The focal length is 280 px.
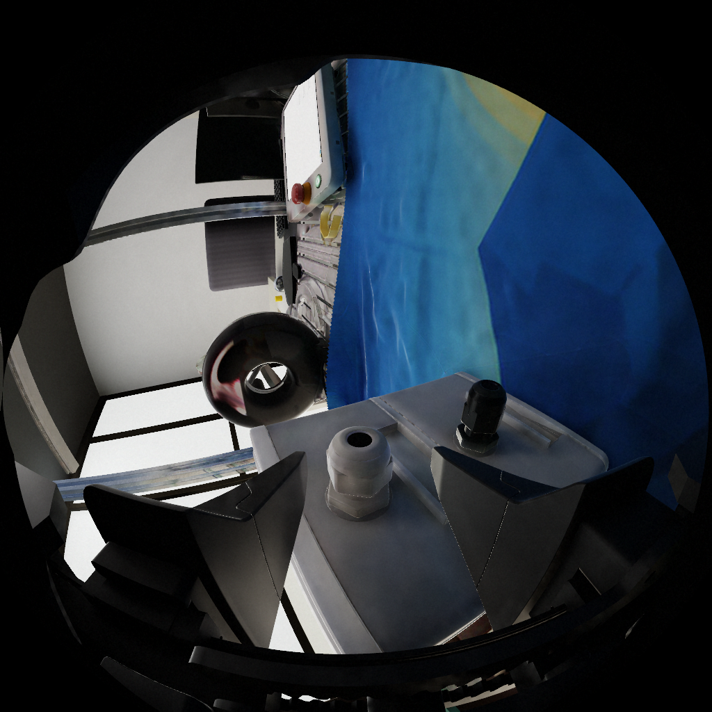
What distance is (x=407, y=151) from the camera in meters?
0.258

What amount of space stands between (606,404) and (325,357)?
1.504 feet

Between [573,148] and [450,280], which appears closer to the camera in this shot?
[573,148]

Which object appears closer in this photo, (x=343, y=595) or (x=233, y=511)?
(x=233, y=511)

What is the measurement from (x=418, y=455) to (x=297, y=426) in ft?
0.265

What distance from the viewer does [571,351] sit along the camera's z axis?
0.519 ft

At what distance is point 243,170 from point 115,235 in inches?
16.49

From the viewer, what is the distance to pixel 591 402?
0.485ft

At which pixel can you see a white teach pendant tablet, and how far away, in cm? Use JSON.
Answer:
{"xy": [319, 119], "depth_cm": 33.9}

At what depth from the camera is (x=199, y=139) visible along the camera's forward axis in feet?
1.792

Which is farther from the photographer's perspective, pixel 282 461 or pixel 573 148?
pixel 573 148

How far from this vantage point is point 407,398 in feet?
0.720

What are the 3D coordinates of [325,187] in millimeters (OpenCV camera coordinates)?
(-44, -248, 367)

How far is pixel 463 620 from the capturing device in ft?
0.226

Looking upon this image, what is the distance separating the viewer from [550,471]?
13.3cm

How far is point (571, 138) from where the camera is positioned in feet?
0.365

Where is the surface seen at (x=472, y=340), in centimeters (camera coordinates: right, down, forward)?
(10.5, -1.4, 24.3)

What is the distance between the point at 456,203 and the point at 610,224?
142mm
